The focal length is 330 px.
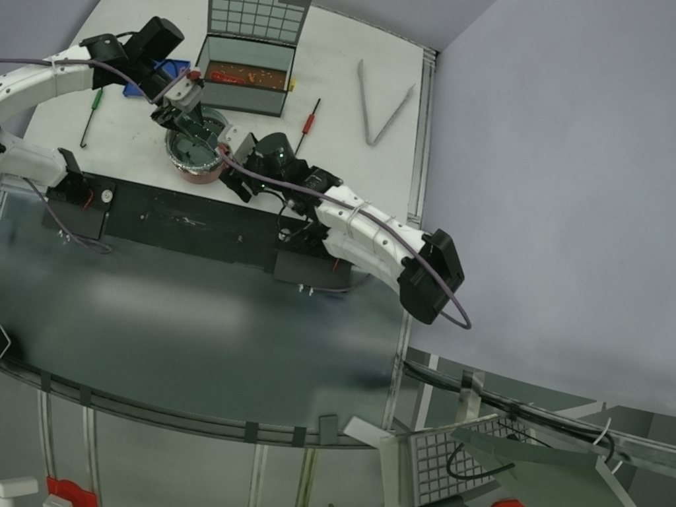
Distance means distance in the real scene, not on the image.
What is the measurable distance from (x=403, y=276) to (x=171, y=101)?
431mm

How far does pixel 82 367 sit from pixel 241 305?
0.441 m

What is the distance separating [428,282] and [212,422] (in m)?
0.610

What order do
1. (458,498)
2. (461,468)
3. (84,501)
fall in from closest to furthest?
1. (458,498)
2. (461,468)
3. (84,501)

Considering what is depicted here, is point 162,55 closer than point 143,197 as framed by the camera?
Yes

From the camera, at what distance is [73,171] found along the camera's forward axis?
0.483 meters

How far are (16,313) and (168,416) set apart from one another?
0.482 metres

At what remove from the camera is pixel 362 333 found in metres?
0.795

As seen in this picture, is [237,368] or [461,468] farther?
[237,368]

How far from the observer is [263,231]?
0.742 meters

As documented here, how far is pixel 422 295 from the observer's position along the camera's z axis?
426 millimetres

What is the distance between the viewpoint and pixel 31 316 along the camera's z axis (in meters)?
0.541

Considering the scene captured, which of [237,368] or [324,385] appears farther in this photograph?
[324,385]

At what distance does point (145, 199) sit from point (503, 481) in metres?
0.876

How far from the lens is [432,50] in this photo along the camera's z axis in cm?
98.2

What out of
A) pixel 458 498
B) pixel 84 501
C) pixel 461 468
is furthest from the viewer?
pixel 84 501

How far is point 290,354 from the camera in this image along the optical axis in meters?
0.737

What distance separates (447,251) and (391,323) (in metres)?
0.426

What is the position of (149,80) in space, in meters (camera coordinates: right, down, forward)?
(-0.315, -0.289, 0.428)

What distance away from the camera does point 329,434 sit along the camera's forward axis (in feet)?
2.396

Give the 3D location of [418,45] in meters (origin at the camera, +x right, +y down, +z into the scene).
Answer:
(0.285, -0.738, 0.974)

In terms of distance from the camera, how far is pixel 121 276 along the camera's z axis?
0.633 metres

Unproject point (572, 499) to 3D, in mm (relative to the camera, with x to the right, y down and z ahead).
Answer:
(233, 244, 197)
